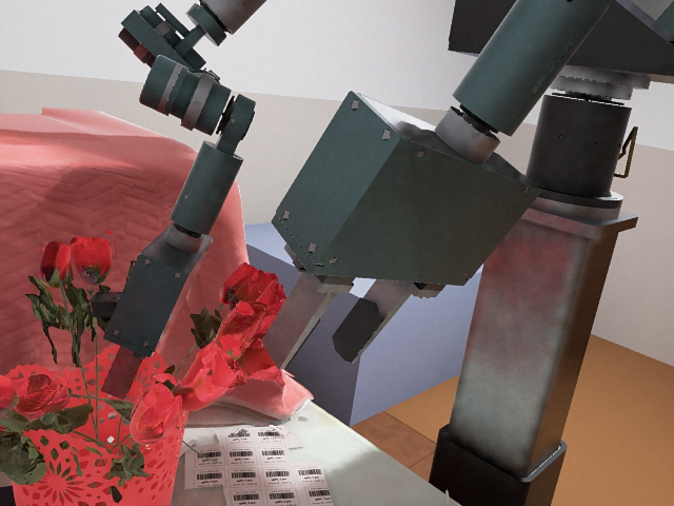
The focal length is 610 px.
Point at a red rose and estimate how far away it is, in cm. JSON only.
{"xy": [216, 380], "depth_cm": 42.6}
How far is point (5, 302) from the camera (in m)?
0.62
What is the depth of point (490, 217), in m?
0.37
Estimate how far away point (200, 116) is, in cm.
53.0
